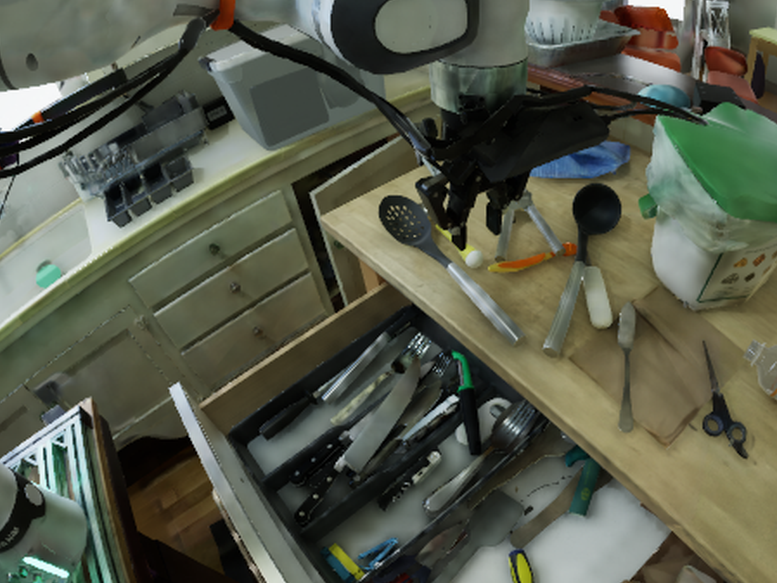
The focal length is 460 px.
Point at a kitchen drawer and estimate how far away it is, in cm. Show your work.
Location: (298, 305)
Edges: (193, 370), (316, 290)
Size in pixels = sqrt((316 - 193)^2 + (370 - 290)^2) = 147 px
Real size: about 45.4 cm
Depth = focal length * real size / size in pixels = 460 * 45.4 / 147 = 142.1 cm
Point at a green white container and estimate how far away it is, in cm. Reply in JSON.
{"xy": [762, 194], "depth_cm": 37.4}
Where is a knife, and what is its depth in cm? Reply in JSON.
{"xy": [301, 474], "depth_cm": 68.2}
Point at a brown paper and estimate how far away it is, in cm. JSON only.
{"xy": [665, 397], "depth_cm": 48.0}
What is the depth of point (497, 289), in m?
0.64
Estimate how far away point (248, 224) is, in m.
1.16
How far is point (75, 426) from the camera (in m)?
0.70
